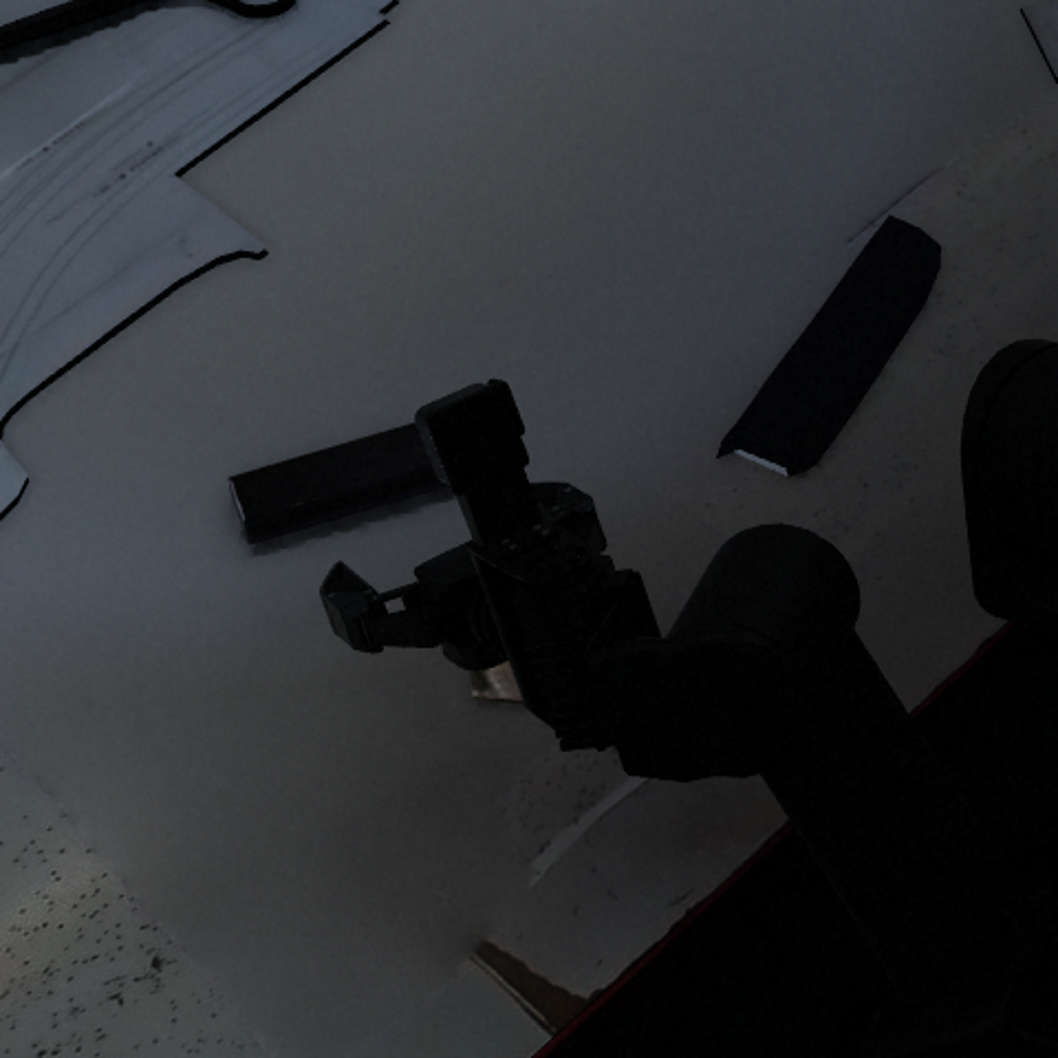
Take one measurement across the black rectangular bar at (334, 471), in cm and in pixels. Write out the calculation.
Physical size ~ 4.6 cm
Opposite edges: (327, 447), (347, 515)
Apparent size = sqrt((347 - 327)**2 + (515 - 447)**2) = 71 px
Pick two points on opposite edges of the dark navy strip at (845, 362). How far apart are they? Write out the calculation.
Physical size ~ 6.0 cm
Opposite edges: (802, 330), (874, 383)
Apparent size = sqrt((874 - 802)**2 + (383 - 330)**2) = 89 px
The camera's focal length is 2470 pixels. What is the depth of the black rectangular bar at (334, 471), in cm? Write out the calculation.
Distance = focal length * physical size / apparent size = 2470 * 4.6 / 71 = 160.0 cm
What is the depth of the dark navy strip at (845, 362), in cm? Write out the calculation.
Distance = focal length * physical size / apparent size = 2470 * 6.0 / 89 = 166.5 cm
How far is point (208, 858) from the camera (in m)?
1.439
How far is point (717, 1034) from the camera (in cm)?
224.4
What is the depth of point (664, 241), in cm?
166.7
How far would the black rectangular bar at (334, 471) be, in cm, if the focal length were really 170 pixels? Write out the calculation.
Distance = focal length * physical size / apparent size = 170 * 4.6 / 71 = 11.0 cm
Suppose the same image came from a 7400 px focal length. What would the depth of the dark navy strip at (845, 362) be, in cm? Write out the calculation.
Distance = focal length * physical size / apparent size = 7400 * 6.0 / 89 = 498.9 cm
